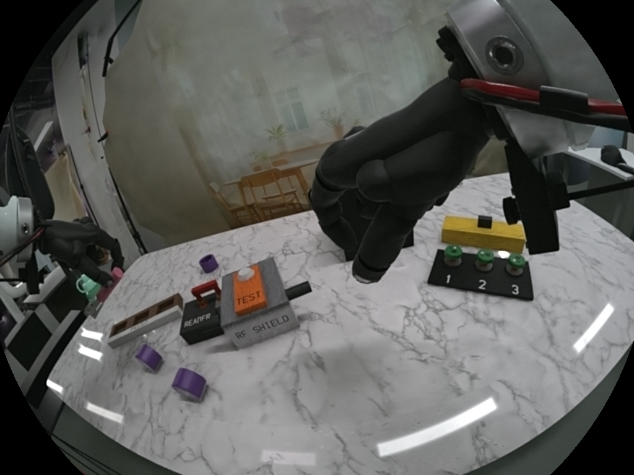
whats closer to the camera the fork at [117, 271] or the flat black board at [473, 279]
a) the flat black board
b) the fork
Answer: b
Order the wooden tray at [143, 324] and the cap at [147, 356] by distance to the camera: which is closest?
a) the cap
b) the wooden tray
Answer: a
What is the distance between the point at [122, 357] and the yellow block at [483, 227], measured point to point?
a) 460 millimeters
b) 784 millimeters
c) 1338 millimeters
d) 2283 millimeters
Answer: b
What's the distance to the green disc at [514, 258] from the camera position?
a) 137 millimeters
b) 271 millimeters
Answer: b
